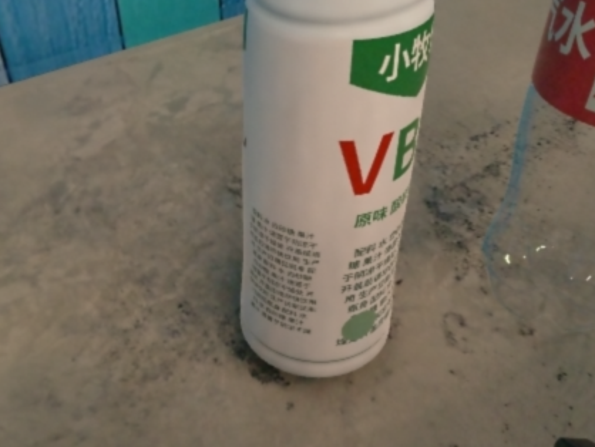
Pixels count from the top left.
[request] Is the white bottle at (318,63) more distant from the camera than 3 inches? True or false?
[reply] true
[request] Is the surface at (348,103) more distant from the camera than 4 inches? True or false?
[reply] true
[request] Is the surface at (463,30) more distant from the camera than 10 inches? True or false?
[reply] true
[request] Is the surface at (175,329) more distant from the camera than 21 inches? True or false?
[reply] false
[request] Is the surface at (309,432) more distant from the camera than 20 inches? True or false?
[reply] false
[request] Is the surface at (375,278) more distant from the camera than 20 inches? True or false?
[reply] false
